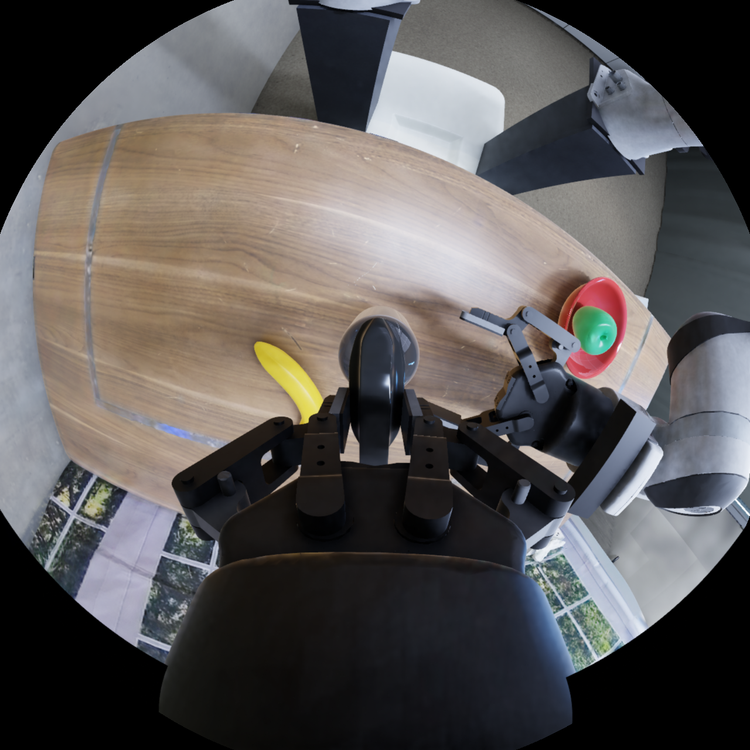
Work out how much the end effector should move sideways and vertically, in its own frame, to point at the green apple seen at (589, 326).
The sideways and vertical offset from the gripper's axis to the green apple seen at (589, 326) is 29.5 centimetres right and 3.7 centimetres up.
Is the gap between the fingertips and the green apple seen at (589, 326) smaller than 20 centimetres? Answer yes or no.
No.
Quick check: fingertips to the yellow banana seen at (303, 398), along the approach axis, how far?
Around 16.2 centimetres forward.
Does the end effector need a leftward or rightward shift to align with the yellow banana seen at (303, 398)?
I'm going with left.
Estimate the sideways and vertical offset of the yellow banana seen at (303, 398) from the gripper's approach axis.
Move the gripper 9.0 centimetres left and 6.4 centimetres down.
